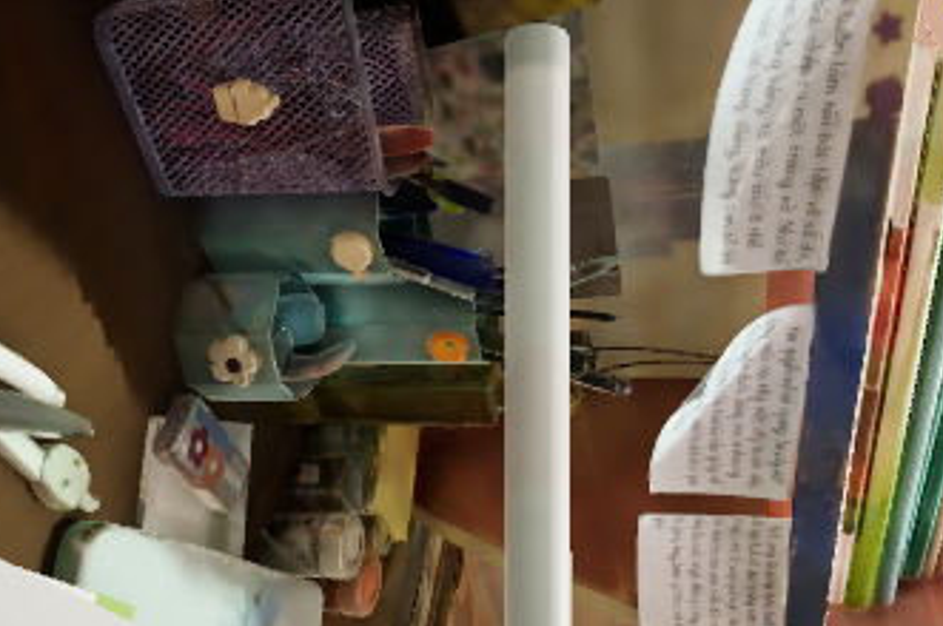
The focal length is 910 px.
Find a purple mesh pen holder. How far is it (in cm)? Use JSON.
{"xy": [115, 32], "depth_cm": 32.5}
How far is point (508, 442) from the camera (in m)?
0.087
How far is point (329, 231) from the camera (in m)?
0.382
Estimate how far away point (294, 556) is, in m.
0.449
